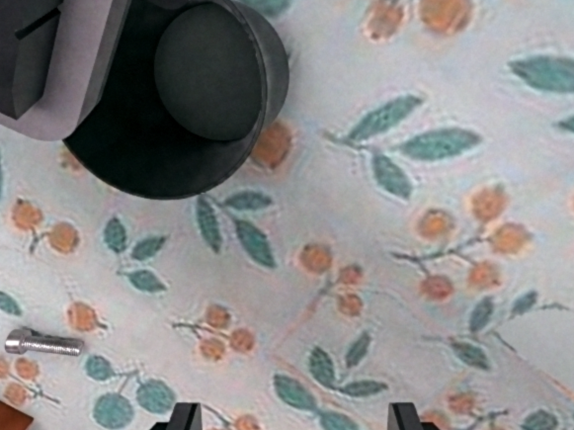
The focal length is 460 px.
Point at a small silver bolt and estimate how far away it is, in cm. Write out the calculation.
Position in the image: (32, 343)
Opposite edges: (5, 341), (82, 344)
Size in pixels = √((82 - 5)² + (344 - 341)²) = 77 px
Physical size ≈ 5.2 cm
Depth = focal length × physical size / size in pixels = 460 × 5.2 / 77 = 31.1 cm
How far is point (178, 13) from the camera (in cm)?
25.6
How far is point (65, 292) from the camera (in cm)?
32.7
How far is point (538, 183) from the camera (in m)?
0.266
